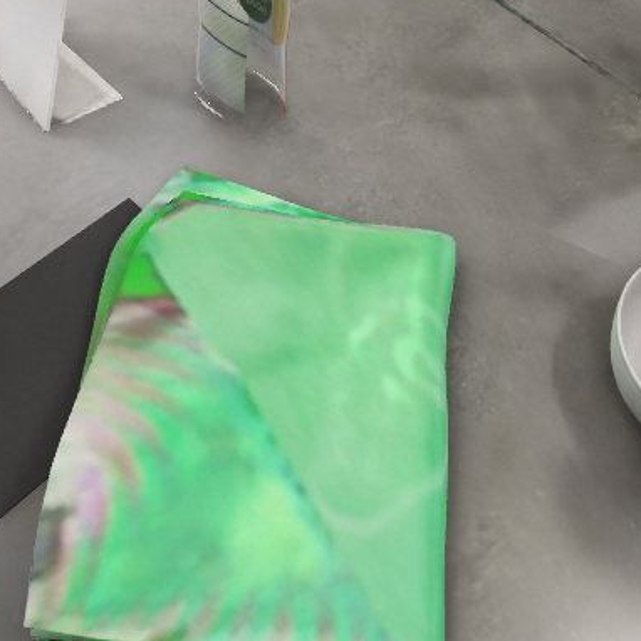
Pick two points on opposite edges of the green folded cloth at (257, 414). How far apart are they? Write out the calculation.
Real size: about 24.3 cm
Endpoints: (74, 405), (447, 425)
Size in the image = sqrt((447 - 74)^2 + (425 - 405)^2) = 374 px
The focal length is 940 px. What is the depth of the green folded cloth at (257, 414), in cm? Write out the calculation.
Depth = focal length * real size / size in the image = 940 * 24.3 / 374 = 61.1 cm
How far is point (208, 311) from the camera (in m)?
0.650
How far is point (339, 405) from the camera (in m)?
0.630
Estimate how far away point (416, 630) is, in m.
0.573
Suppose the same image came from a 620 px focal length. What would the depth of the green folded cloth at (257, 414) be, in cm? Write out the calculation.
Depth = focal length * real size / size in the image = 620 * 24.3 / 374 = 40.3 cm
